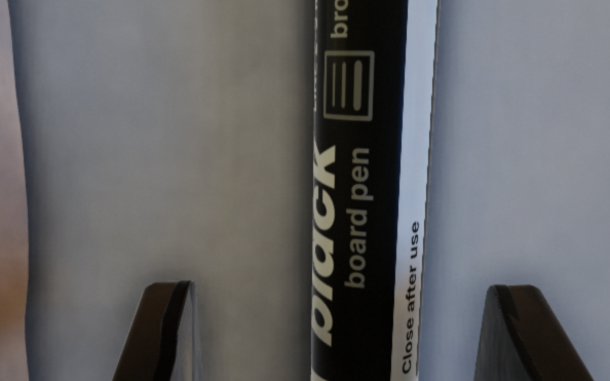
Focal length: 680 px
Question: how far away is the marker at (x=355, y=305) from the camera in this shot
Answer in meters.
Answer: 0.100m

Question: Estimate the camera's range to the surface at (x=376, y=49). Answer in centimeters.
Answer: 9.3cm

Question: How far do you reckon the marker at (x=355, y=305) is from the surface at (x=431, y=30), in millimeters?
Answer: 41mm

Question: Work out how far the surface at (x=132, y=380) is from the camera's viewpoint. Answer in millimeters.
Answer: 76mm

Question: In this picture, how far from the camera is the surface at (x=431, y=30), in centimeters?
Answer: 9.6cm

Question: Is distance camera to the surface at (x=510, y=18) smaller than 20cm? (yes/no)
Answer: yes

